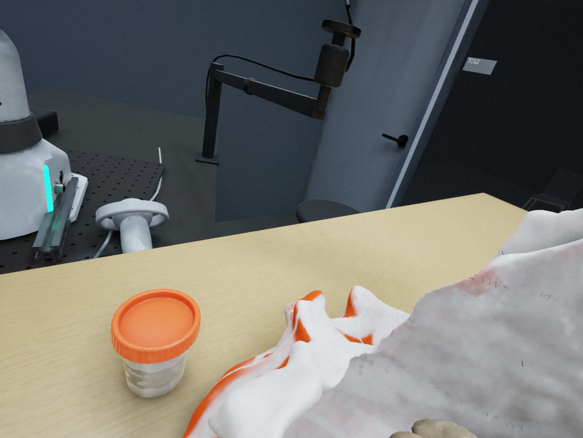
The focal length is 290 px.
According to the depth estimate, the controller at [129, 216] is 0.40 m from the camera.
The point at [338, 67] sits 0.33 m from the camera.
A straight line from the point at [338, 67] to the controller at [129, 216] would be 0.33 m long.
